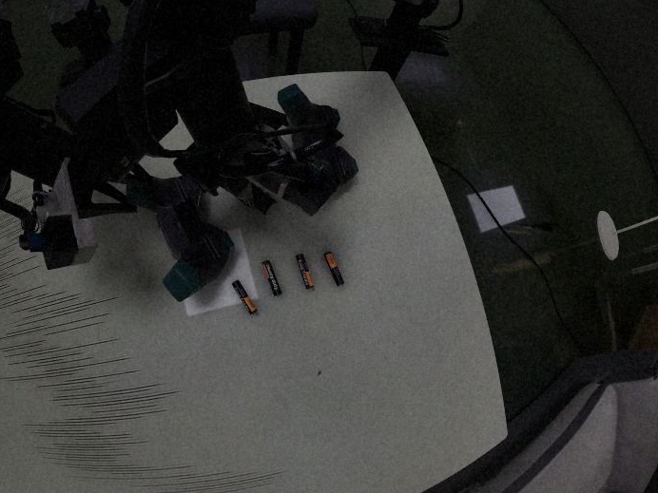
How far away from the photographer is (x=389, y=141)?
415 millimetres

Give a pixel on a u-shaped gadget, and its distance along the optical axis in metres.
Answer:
(188, 239), 0.288 metres

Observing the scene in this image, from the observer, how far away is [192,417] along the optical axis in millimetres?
273

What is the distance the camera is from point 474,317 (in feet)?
1.231

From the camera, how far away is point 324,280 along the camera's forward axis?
34.6cm

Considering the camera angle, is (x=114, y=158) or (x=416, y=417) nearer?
(x=114, y=158)

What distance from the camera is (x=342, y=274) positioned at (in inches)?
13.85

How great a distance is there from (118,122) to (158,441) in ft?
1.170

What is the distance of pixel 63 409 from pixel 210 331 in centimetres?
27.9

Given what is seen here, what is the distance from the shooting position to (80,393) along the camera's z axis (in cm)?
24.1

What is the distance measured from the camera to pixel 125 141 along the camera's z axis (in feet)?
0.421

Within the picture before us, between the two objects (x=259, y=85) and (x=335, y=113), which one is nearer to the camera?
(x=335, y=113)

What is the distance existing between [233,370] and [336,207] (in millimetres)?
242

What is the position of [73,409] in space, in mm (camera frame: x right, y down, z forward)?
(-351, 225, 231)

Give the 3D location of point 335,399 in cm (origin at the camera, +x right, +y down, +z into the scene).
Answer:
(0.7, 18.7, 31.3)

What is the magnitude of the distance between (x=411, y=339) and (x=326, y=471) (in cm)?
21.1

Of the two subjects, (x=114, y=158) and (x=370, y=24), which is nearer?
(x=114, y=158)

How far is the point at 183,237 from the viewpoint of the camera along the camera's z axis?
0.286 metres
